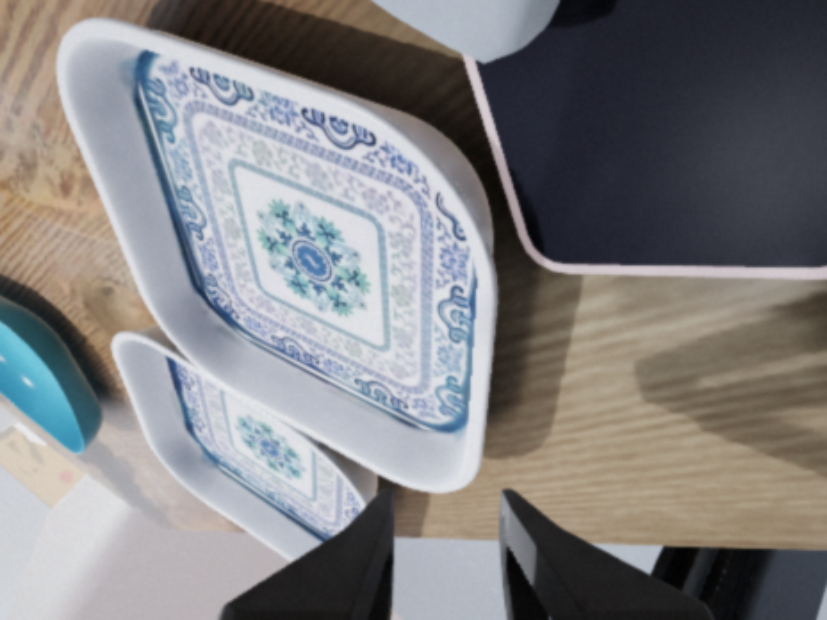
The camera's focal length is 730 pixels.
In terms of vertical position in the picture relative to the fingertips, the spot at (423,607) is further down.
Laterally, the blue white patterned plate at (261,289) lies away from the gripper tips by 2.5 inches left.
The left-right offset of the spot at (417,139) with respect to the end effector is 0.3 inches left.
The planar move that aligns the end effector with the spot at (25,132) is 6.6 inches left and 2.6 inches up.
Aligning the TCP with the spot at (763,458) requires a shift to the right.
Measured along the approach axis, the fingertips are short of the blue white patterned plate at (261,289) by 4.2 inches.
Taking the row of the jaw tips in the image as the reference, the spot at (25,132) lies above it.
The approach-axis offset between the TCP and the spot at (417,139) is 0.8 inches.
